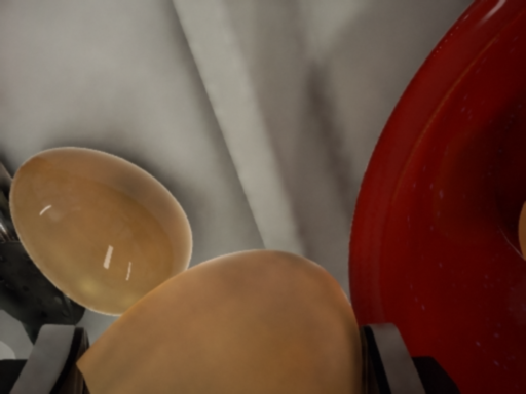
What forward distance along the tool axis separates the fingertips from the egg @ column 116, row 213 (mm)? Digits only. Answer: 59
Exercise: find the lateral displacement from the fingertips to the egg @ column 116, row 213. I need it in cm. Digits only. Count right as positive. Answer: -3.6
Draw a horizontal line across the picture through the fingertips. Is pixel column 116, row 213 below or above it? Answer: above
